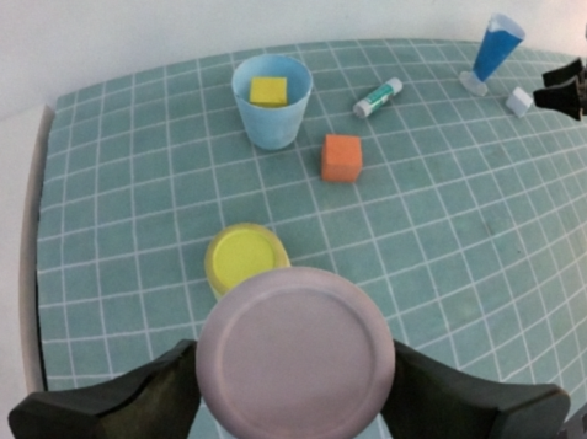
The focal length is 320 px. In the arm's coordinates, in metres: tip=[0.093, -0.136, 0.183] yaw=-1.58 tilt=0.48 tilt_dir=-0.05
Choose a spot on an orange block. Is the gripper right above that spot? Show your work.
Orange block: pixel (345, 151)
Where the gripper would land: (282, 345)
Gap right in the picture ≈ 0.061 m
Gap up in the picture ≈ 0.179 m
Picture right, in the arm's axes = (cos(yaw), sin(yaw)) = (cos(-1.58), sin(-1.58)) = (-0.009, -1.000)
Picture up, in the arm's axes = (-sin(yaw), cos(yaw)) = (1.000, -0.009)
Move = gap right × picture right + gap up × picture up = 0.061 × (-0.009, -1.000) + 0.179 × (1.000, -0.009) = (0.178, -0.063) m
New position = tip + move = (0.093, -0.136) + (0.178, -0.063) = (0.271, -0.199) m
Length of the move = √(0.178² + (-0.063)²) = 0.189 m
Lined up (within 0.02 m)? 0.189 ≥ 0.02, so no
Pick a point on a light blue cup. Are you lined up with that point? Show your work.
Light blue cup: pixel (275, 130)
Where the gripper would land: (282, 345)
Gap right in the picture ≈ -0.008 m
Gap up in the picture ≈ 0.194 m
Picture right, in the arm's axes = (cos(yaw), sin(yaw)) = (cos(-1.58), sin(-1.58)) = (-0.009, -1.000)
Picture up, in the arm's axes = (-sin(yaw), cos(yaw)) = (1.000, -0.009)
Move = gap right × picture right + gap up × picture up = -0.008 × (-0.009, -1.000) + 0.194 × (1.000, -0.009) = (0.194, 0.006) m
New position = tip + move = (0.093, -0.136) + (0.194, 0.006) = (0.287, -0.130) m
Length of the move = √(0.194² + 0.006²) = 0.194 m
Lined up (within 0.02 m)? 0.194 ≥ 0.02, so no
